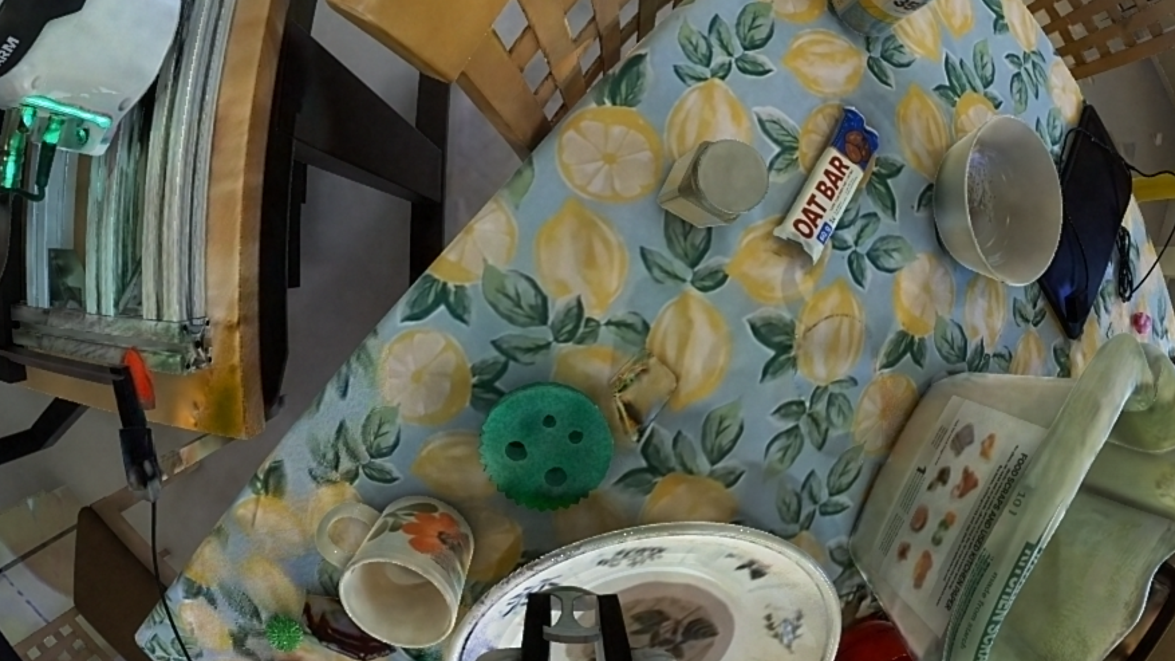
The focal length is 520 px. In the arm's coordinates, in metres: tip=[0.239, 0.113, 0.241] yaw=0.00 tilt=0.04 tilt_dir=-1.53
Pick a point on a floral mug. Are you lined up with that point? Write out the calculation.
Floral mug: pixel (399, 582)
Going straight down, the gripper lands at: (564, 420)
Offset right in the picture ≈ -0.133 m
Offset up in the picture ≈ -0.155 m
Picture right, in the arm's axes = (cos(yaw), sin(yaw)) = (cos(0.00), sin(0.00)) = (1.000, 0.000)
Picture up, in the arm's axes = (-sin(yaw), cos(yaw)) = (0.000, 1.000)
Move = offset right × picture right + offset up × picture up = -0.133 × (1.000, 0.000) + (-0.155) × (0.000, 1.000) = (-0.133, -0.155) m
New position = tip + move = (0.239, 0.113) + (-0.133, -0.155) = (0.106, -0.042) m
Distance to move = √((-0.133)² + (-0.155)²) = 0.204 m
Lined up (within 0.02 m)? 0.204 ≥ 0.02, so no
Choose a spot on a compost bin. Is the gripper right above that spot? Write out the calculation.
Compost bin: pixel (969, 531)
Going straight down, the gripper lands at: (564, 420)
Offset right in the picture ≈ 0.276 m
Offset up in the picture ≈ -0.074 m
Picture right, in the arm's axes = (cos(yaw), sin(yaw)) = (cos(0.00), sin(0.00)) = (1.000, 0.000)
Picture up, in the arm's axes = (-sin(yaw), cos(yaw)) = (0.000, 1.000)
Move = offset right × picture right + offset up × picture up = 0.276 × (1.000, 0.000) + (-0.074) × (0.000, 1.000) = (0.276, -0.074) m
New position = tip + move = (0.239, 0.113) + (0.276, -0.074) = (0.515, 0.039) m
Distance to move = √(0.276² + (-0.074)²) = 0.286 m
Lined up (within 0.02 m)? 0.286 ≥ 0.02, so no
